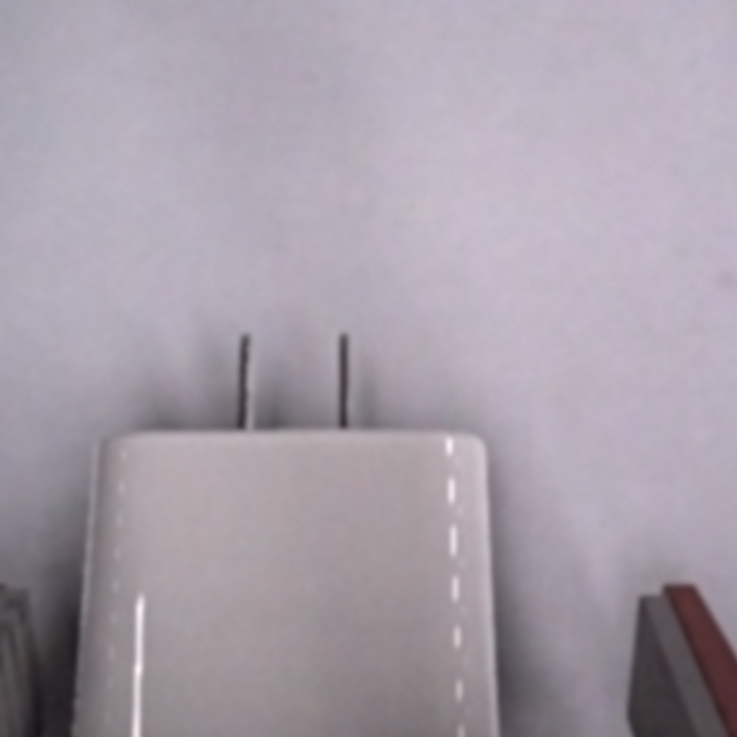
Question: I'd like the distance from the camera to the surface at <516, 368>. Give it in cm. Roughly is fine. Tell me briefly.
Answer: I'd estimate 16cm.

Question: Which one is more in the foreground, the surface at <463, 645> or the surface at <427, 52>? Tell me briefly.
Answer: The surface at <463, 645> sits closer.

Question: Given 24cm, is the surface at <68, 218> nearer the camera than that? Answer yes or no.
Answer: yes

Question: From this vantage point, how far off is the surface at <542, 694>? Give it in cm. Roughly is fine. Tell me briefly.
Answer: Estimated at 15cm.

